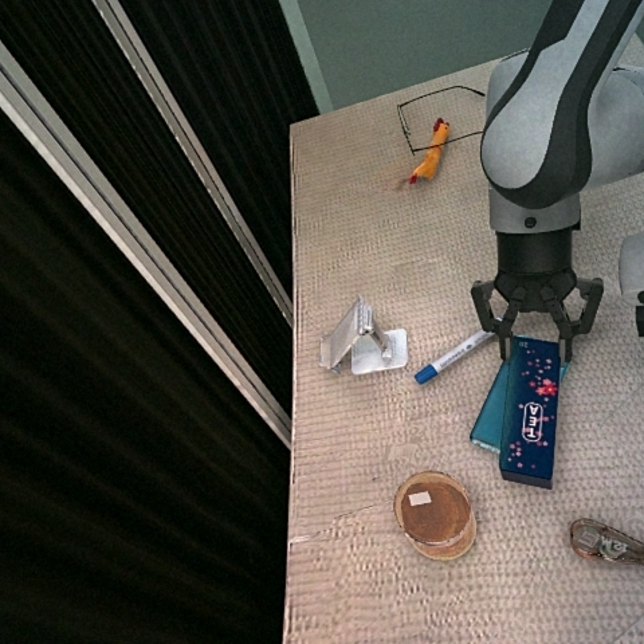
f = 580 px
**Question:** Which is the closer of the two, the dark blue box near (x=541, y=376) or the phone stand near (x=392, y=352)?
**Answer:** dark blue box

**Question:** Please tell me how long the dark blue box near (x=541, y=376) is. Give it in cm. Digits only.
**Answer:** 17.3

